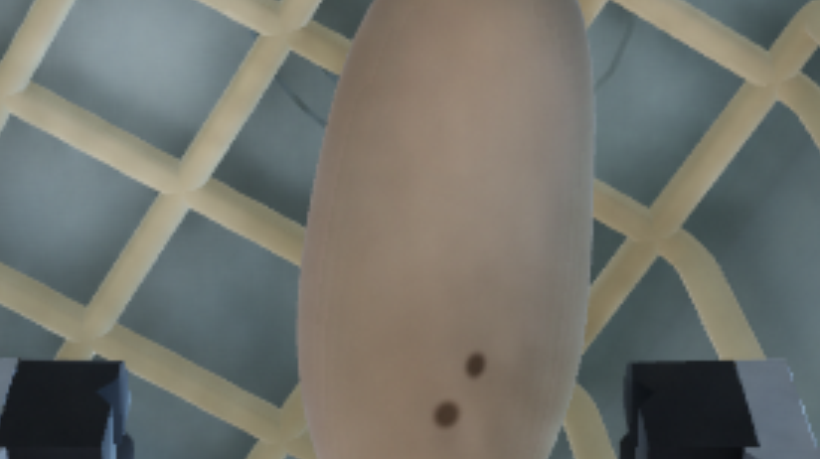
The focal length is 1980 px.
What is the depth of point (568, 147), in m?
0.219
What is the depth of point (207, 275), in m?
0.260
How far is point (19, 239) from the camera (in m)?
0.257
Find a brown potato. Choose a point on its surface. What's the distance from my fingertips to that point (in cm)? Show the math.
Where the fingertips would meet: pixel (376, 413), depth ≈ 18.9 cm
Brown potato: pixel (410, 257), depth ≈ 21.8 cm
Ahead = object depth − fingertip depth = 21.8 − 18.9 = 2.9 cm
Right of the fingertips ≈ 0.4 cm
Down from the fingertips ≈ -1.6 cm
Distance = √(ahead² + right² + down²) = √(2.9² + 0.4² + (-1.6)²) = 3.3 cm
